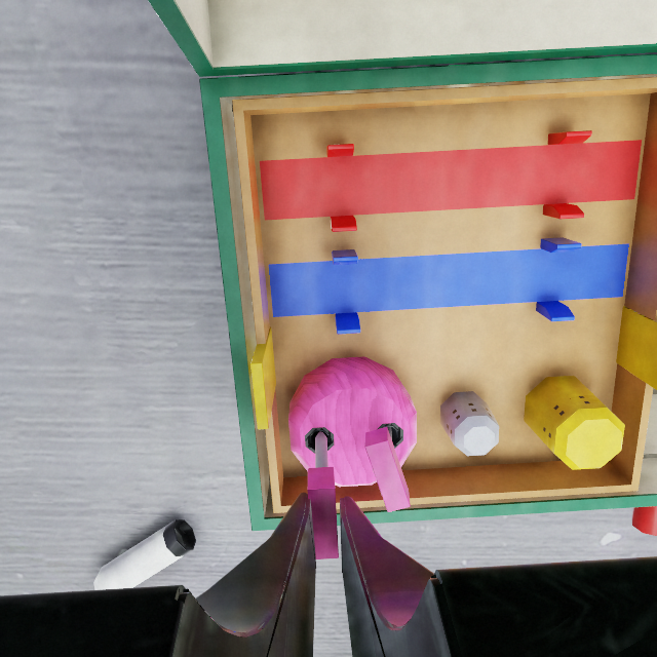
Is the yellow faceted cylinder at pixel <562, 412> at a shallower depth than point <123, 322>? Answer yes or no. Yes.
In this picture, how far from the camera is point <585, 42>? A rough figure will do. Approximately 0.14 meters.
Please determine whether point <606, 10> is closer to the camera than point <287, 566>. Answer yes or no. No.
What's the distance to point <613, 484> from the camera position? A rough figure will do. Approximately 0.19 meters.
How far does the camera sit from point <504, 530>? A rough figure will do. Approximately 0.30 meters.
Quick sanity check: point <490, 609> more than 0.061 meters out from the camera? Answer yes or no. No.
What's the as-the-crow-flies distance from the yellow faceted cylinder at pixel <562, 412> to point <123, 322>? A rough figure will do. Approximately 0.19 meters.
